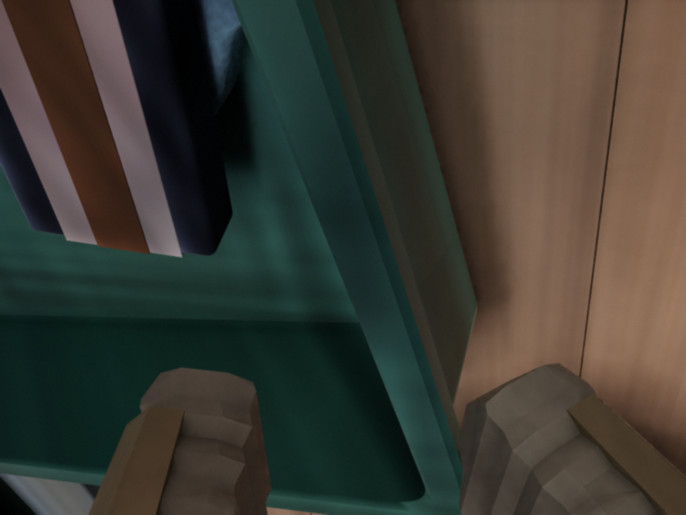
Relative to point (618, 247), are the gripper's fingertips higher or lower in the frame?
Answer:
lower
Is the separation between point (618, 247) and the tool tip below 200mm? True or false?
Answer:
true
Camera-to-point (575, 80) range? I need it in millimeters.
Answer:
191
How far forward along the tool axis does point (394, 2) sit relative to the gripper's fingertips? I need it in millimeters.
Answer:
108
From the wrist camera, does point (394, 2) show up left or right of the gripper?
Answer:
right
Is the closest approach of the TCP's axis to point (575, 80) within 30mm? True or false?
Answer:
false
